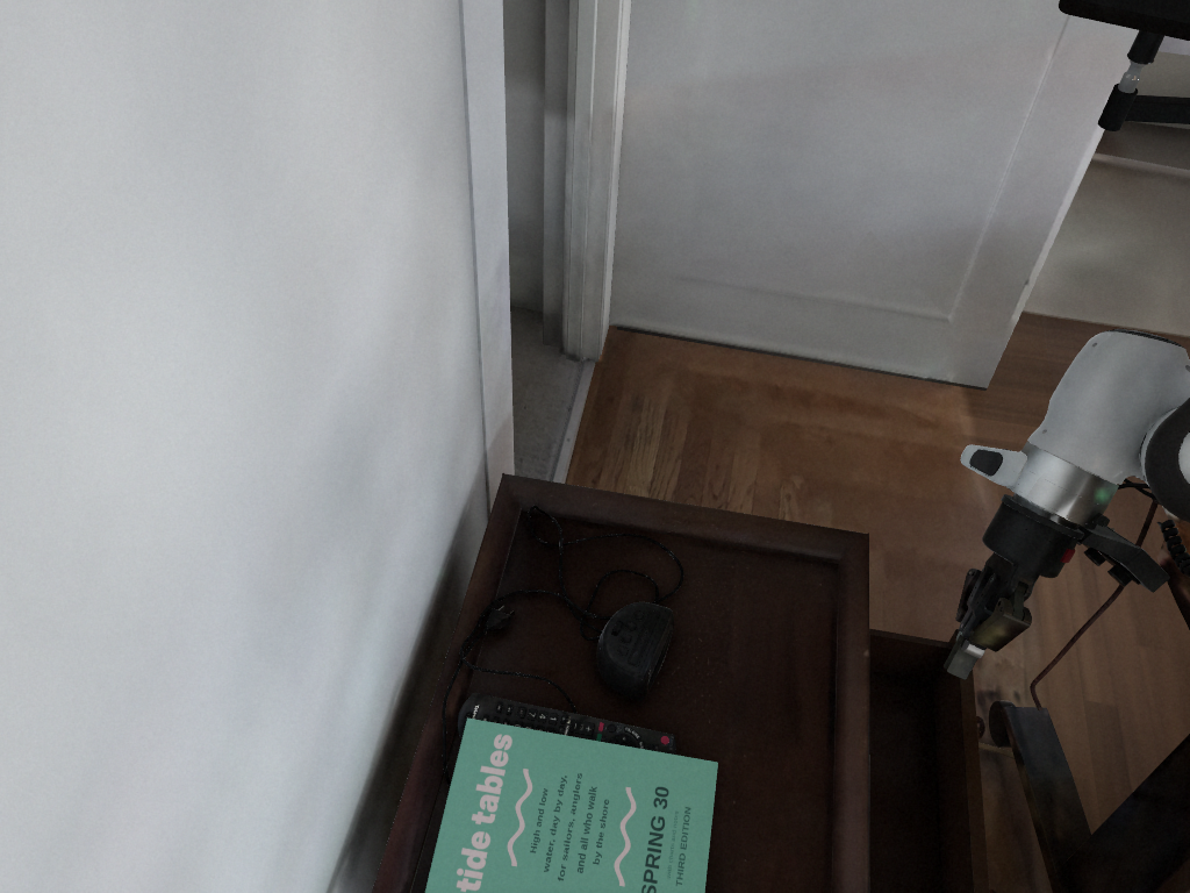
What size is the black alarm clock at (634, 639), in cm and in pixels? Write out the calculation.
Physical size ≈ 9.6 cm
Edge pixels: (615, 690), (649, 603)
Size in the image = √((649 - 615)² + (690 - 603)²) = 93 px
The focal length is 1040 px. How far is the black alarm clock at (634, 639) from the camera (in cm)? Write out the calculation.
Distance = focal length · physical size / size in the image = 1040 · 9.6 / 93 = 107.4 cm
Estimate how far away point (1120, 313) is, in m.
2.526
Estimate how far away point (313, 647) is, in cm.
75.8
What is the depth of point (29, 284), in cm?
37.9
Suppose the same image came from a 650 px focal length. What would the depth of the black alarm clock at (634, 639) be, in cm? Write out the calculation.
Distance = focal length · physical size / size in the image = 650 · 9.6 / 93 = 67.1 cm
